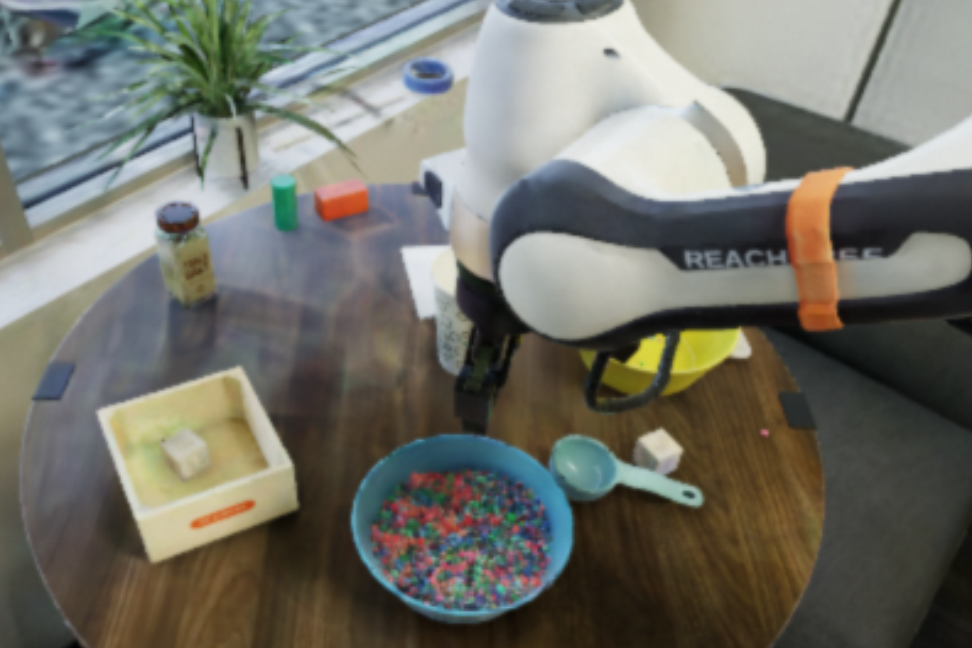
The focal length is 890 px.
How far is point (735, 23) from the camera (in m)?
2.026
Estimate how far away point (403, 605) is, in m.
0.724
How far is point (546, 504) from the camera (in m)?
0.739
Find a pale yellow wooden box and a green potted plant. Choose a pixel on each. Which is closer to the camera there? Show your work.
Pale yellow wooden box: at (236, 499), depth ≈ 73.5 cm
Green potted plant: at (234, 155), depth ≈ 143.2 cm
Compare the depths: 73.5 < 143.2
Closer: pale yellow wooden box
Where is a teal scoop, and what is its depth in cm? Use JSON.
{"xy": [595, 477], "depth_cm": 81.7}
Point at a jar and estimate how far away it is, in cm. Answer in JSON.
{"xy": [187, 288], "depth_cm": 94.5}
